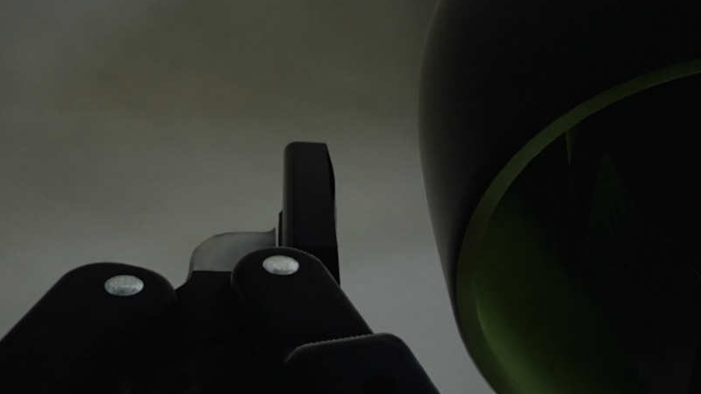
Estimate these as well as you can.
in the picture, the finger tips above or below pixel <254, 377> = above
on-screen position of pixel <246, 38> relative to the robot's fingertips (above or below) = above
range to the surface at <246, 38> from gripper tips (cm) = 12
